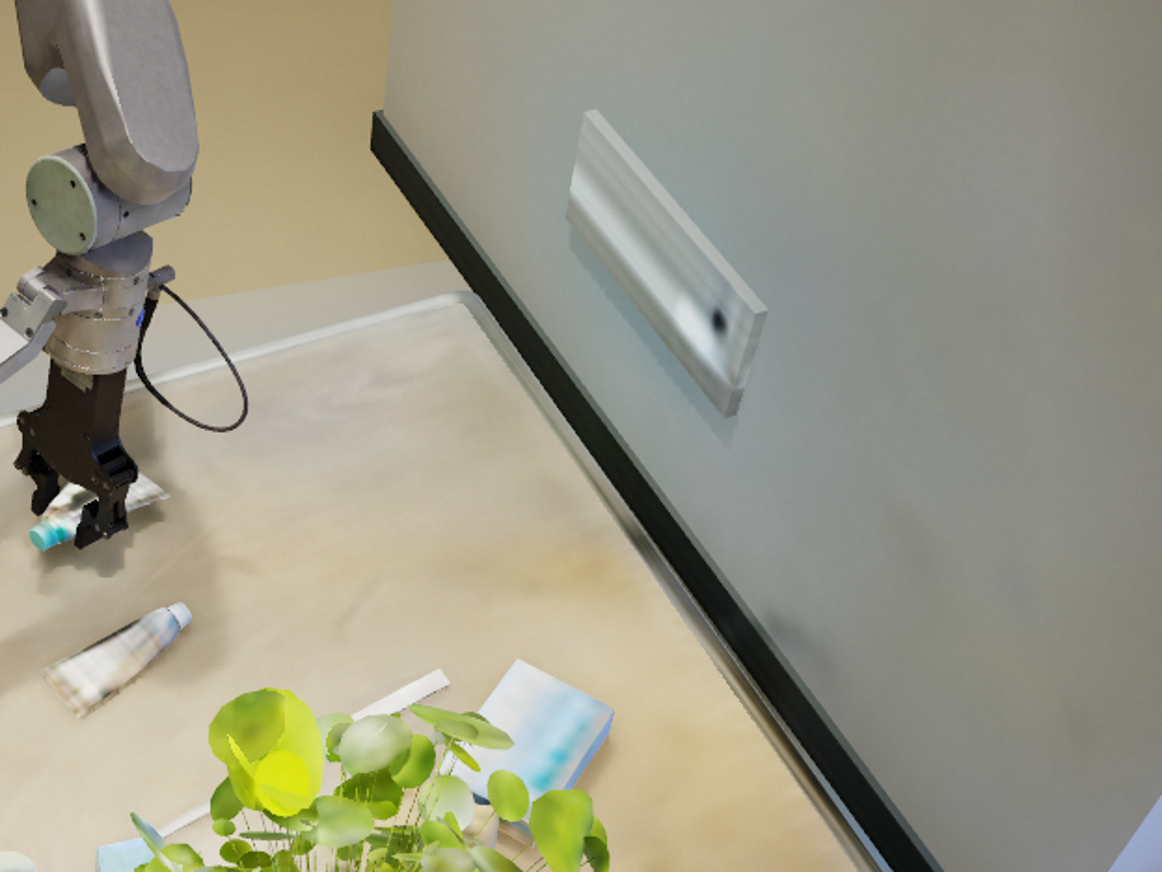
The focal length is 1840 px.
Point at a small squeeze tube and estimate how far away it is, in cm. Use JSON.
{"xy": [151, 630], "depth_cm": 121.5}
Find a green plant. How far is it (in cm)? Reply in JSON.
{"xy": [384, 749], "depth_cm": 90.3}
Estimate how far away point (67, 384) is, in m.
1.168
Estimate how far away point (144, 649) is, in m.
1.209
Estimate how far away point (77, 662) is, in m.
1.203
